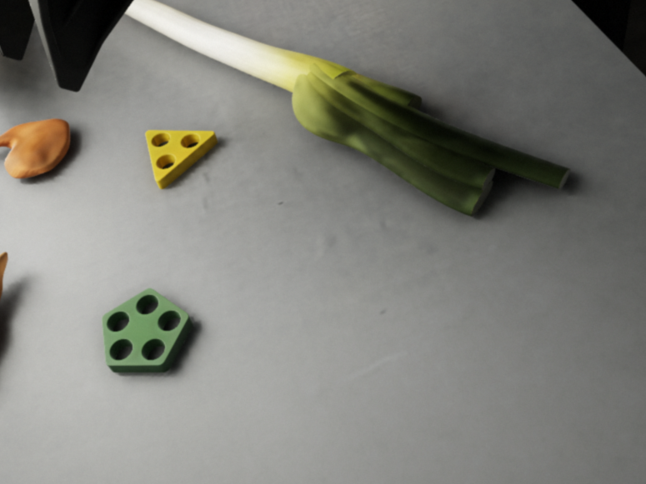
| camera-to-yellow triangle block located at x=167, y=177 distance | 19.0 inches |
| closest to lens, the green pentagon block located at x=137, y=329 or the surface at x=351, y=467 | the surface at x=351, y=467 |
| farther item, the surface at x=274, y=419 vs the surface at x=396, y=120 | the surface at x=396, y=120 |
| sensor-to-long vegetable located at x=442, y=156 distance | 17.2 inches |
| camera depth of the surface at x=308, y=82 | 19.1 inches |
| true distance the green pentagon block located at x=137, y=329 to the long vegetable located at x=442, y=156 | 7.7 inches |
